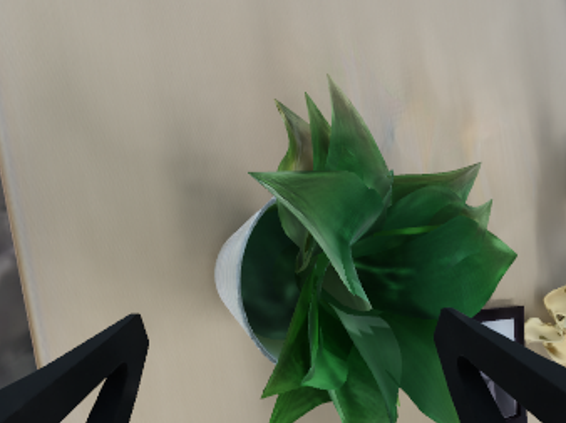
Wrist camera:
Q: wrist view, fingers at the surface at (312, 199), up or down? Answer in JSON.
A: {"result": "up"}
Q: Would a 18 cm advance of the TCP along its approach vector fall short of the green plant @ (287, 276)? Answer in JSON.
A: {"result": false}
Q: fingertips to the surface at (310, 107), full move in tool frame pls
(Unit: centimeters) Answer in JSON. Positive means left and down and forward.
A: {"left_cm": -1.0, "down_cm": -5.5, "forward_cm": 7.9}
Q: How far is the surface at (312, 199) laterally from where the fingertips are, in centimeters? Answer in JSON. Use signs: + is left.
A: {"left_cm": -0.9}
Q: For the hand to aim right at the surface at (288, 184), up or down according to its camera? Answer in JSON.
A: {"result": "up"}
Q: Along the tool's pointing axis, how far past the tip is the surface at (312, 199), in centimeters? Answer in JSON.
A: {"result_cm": 3.6}
